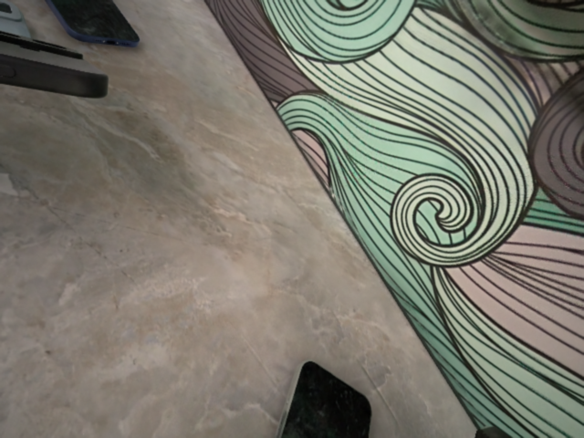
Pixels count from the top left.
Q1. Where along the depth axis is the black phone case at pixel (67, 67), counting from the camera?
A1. 12.2 centimeters

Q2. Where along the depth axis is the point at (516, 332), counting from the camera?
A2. 32.6 centimeters

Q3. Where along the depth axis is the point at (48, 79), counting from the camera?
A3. 11.7 centimeters

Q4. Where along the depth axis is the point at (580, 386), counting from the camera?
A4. 29.6 centimeters

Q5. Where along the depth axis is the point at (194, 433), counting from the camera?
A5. 18.4 centimeters

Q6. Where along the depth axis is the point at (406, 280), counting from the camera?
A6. 39.9 centimeters

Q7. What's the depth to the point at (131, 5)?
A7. 39.7 centimeters

